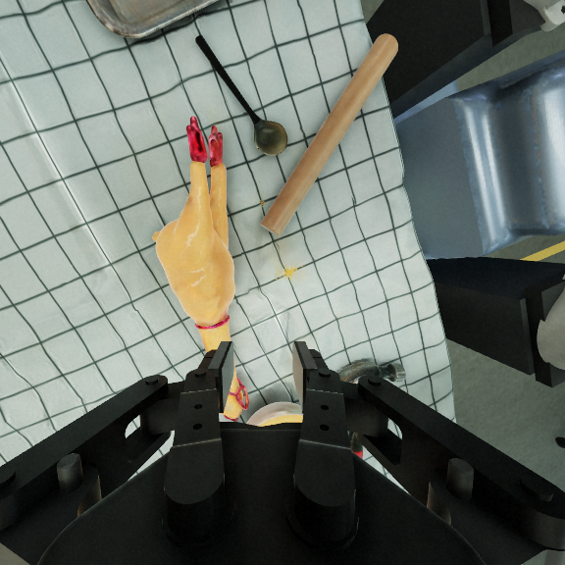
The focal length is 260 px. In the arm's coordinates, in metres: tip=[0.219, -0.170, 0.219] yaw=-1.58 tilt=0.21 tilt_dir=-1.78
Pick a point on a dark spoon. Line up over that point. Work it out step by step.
Dark spoon: pixel (271, 134)
Where the gripper would land: (235, 293)
Error right in the image ≈ 0.045 m
Error up in the image ≈ 0.180 m
Image right, in the arm's axes = (cos(yaw), sin(yaw)) = (cos(-1.58), sin(-1.58)) = (-0.009, -1.000)
Image up, in the arm's axes = (-sin(yaw), cos(yaw)) = (1.000, -0.009)
Move = error right · image right + error up · image up = 0.045 · (-0.009, -1.000) + 0.180 · (1.000, -0.009) = (0.180, -0.047) m
New position = tip + move = (0.219, -0.170) + (0.180, -0.047) = (0.399, -0.217) m
Distance to move = √(0.180² + (-0.047)²) = 0.186 m
Already lined up (within 0.02 m)? 0.186 ≥ 0.02, so no
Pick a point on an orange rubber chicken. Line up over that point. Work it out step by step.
Orange rubber chicken: pixel (200, 233)
Where the gripper would land: (235, 293)
Error right in the image ≈ -0.035 m
Error up in the image ≈ 0.073 m
Image right, in the arm's axes = (cos(yaw), sin(yaw)) = (cos(-1.58), sin(-1.58)) = (-0.009, -1.000)
Image up, in the arm's axes = (-sin(yaw), cos(yaw)) = (1.000, -0.009)
Move = error right · image right + error up · image up = -0.035 · (-0.009, -1.000) + 0.073 · (1.000, -0.009) = (0.073, 0.034) m
New position = tip + move = (0.219, -0.170) + (0.073, 0.034) = (0.292, -0.136) m
Distance to move = √(0.073² + 0.034²) = 0.081 m
Already lined up (within 0.02 m)? 0.081 ≥ 0.02, so no
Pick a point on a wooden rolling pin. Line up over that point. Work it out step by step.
Wooden rolling pin: pixel (348, 104)
Where the gripper would land: (235, 293)
Error right in the image ≈ 0.125 m
Error up in the image ≈ 0.205 m
Image right, in the arm's axes = (cos(yaw), sin(yaw)) = (cos(-1.58), sin(-1.58)) = (-0.009, -1.000)
Image up, in the arm's axes = (-sin(yaw), cos(yaw)) = (1.000, -0.009)
Move = error right · image right + error up · image up = 0.125 · (-0.009, -1.000) + 0.205 · (1.000, -0.009) = (0.204, -0.127) m
New position = tip + move = (0.219, -0.170) + (0.204, -0.127) = (0.423, -0.297) m
Distance to move = √(0.204² + (-0.127)²) = 0.240 m
Already lined up (within 0.02 m)? 0.240 ≥ 0.02, so no
